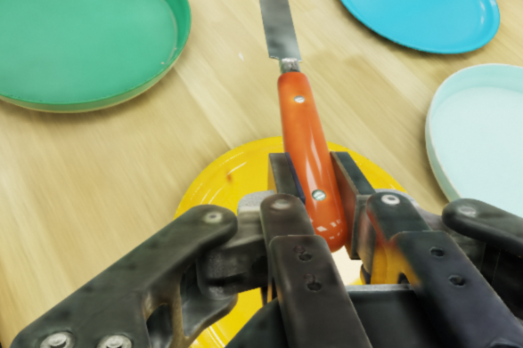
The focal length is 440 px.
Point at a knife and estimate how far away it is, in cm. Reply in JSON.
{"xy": [295, 136], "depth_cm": 16.3}
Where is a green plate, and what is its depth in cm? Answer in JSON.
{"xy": [111, 16], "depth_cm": 37.6}
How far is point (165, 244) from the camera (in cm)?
9.9
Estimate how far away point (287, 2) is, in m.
0.25
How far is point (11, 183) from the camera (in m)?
0.28
